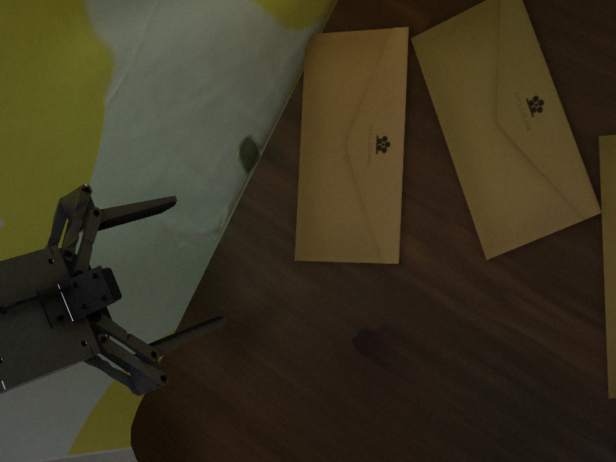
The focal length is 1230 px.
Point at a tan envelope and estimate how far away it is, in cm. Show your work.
Location: (534, 159)
Edges: (461, 12), (544, 236)
Size in pixels = √((544 - 461)² + (236 - 12)²) = 239 px
Real size ≈ 21.0 cm
Distance = focal length × real size / size in pixels = 1230 × 21.0 / 239 = 108.1 cm
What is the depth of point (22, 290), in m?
0.82
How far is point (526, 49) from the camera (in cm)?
103.6
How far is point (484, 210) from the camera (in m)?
1.04
